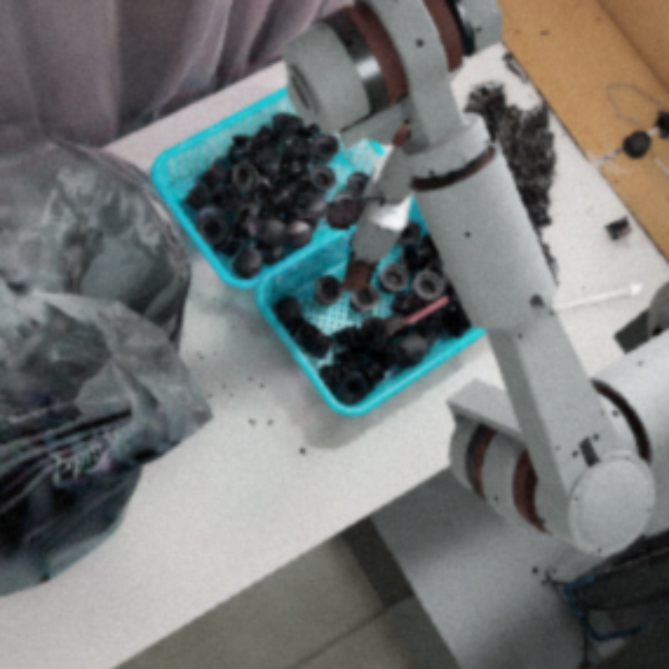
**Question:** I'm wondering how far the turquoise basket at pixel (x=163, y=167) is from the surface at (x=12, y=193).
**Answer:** 0.26 m

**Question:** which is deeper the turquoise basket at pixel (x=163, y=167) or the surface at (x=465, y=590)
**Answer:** the surface at (x=465, y=590)

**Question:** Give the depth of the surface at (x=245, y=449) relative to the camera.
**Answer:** 1.39 m

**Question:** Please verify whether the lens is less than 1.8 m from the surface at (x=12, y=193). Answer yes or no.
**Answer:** yes

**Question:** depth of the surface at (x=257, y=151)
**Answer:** 1.48 m

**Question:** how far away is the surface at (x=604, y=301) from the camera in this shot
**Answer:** 1.55 m

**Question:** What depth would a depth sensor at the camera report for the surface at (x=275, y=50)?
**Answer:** 1.54 m

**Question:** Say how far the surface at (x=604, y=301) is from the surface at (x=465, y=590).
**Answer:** 0.50 m

